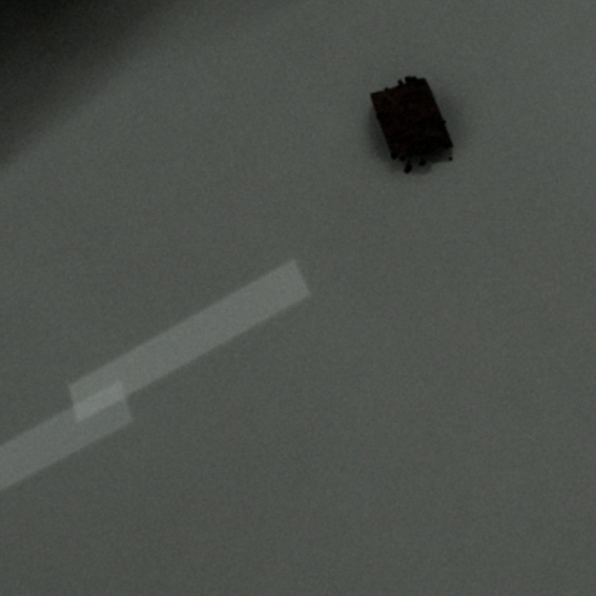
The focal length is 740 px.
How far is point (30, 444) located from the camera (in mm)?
122

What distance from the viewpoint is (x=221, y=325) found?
0.12 m

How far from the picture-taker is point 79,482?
0.12 metres

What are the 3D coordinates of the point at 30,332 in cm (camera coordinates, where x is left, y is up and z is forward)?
(5.0, -0.7, 13.3)

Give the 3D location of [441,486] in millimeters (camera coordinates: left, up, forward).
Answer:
(-18, -25, 95)

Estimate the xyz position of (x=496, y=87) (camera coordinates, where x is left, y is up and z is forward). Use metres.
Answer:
(-0.034, 0.036, 0.120)

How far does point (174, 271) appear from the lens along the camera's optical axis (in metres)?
0.13

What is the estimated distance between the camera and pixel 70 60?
0.551 feet

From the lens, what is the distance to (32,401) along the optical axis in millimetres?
126

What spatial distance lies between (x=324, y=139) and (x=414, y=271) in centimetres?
3.2

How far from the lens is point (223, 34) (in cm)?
15.1

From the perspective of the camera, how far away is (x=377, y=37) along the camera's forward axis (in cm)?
13.5

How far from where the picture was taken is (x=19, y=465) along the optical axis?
0.396ft
